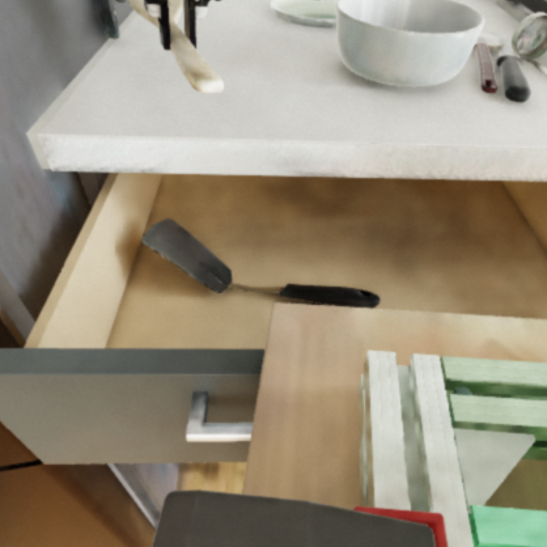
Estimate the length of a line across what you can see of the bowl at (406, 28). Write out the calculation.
Actual span ~ 16.3 cm
Edge pixels: (336, 38), (477, 38)
Span in the image = 477 - 336 = 141 px
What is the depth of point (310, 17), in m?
0.660
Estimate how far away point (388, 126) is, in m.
0.451
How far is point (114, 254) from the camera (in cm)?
50.1
